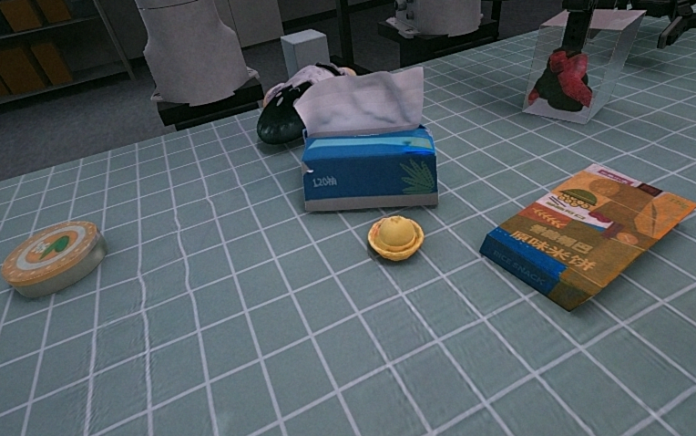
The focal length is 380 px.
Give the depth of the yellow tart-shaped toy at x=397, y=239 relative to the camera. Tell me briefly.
The yellow tart-shaped toy at x=397, y=239 sits about 12.4 inches away.
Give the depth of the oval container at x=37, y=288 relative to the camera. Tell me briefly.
The oval container at x=37, y=288 sits about 13.2 inches away.
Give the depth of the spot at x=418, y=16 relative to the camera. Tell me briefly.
The spot at x=418, y=16 sits about 29.2 inches away.
